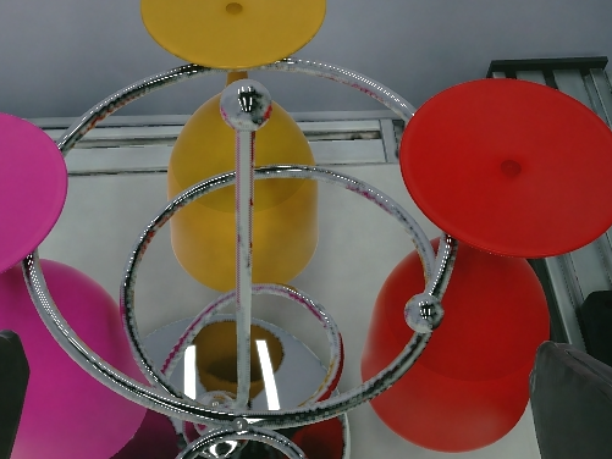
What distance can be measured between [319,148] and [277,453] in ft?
0.81

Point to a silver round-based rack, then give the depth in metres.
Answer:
[235,387], 0.488 metres

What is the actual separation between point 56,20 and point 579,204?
42.9 cm

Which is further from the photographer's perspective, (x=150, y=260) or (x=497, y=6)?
(x=497, y=6)

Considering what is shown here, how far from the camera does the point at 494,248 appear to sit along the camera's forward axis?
0.880ft

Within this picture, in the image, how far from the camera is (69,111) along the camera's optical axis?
26.52 inches

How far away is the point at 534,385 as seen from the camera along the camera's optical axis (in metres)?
0.15

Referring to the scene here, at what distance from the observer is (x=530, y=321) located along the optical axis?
1.142ft

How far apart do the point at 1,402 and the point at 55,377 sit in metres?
0.22

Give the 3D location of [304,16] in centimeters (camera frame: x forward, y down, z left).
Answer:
(34.7, -8.6, 0.0)

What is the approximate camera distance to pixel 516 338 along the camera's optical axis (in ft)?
1.13

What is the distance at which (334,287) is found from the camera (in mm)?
558

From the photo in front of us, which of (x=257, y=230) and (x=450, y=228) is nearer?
(x=450, y=228)

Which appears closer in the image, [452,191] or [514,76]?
[452,191]

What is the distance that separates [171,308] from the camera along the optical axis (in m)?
0.54

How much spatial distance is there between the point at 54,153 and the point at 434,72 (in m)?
0.43

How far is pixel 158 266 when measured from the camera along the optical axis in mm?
558

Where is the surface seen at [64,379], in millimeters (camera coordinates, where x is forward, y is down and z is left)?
(353, 61, 99)
